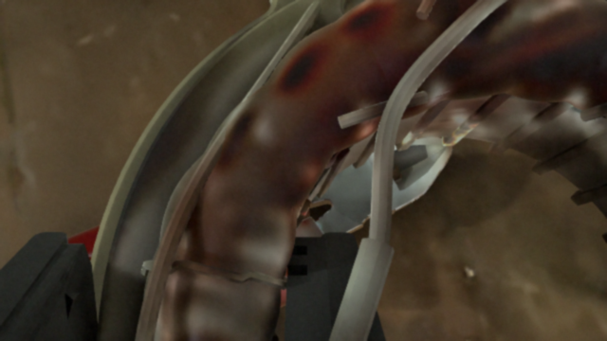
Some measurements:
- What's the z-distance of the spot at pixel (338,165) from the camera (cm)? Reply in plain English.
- The spot at pixel (338,165) lies at roughly 7.0 cm from the camera.
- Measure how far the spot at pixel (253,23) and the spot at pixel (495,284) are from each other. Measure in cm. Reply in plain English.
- Measured point to point, the spot at pixel (253,23) and the spot at pixel (495,284) are 14.8 cm apart.
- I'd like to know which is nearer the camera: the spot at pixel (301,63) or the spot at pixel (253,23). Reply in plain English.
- In the comparison between the spot at pixel (301,63) and the spot at pixel (253,23), the closer to the camera is the spot at pixel (301,63).
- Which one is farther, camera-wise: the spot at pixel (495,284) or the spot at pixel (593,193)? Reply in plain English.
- Between the spot at pixel (495,284) and the spot at pixel (593,193), the more distant from the lens is the spot at pixel (495,284).
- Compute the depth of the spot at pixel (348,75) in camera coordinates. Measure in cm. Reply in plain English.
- The range from the camera to the spot at pixel (348,75) is 6.3 cm.
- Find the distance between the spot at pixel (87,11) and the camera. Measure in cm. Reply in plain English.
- Along the camera's viewing axis, the spot at pixel (87,11) is 23.2 cm out.
